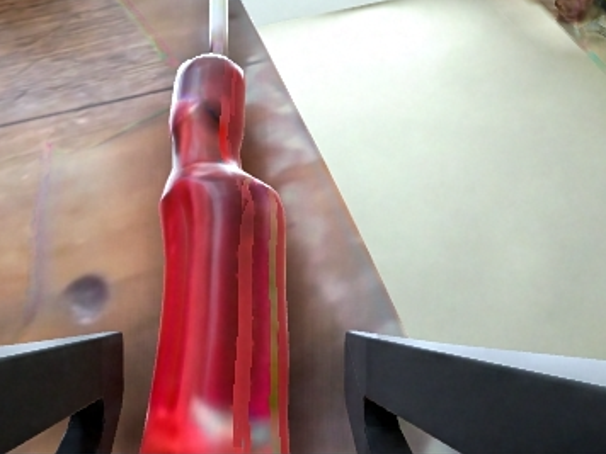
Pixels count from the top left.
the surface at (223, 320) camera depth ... 0.093 m
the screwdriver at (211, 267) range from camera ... 0.097 m
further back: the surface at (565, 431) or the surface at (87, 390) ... the surface at (87, 390)
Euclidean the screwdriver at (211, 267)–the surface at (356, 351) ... 0.030 m
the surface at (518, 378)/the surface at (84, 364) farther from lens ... the surface at (84, 364)
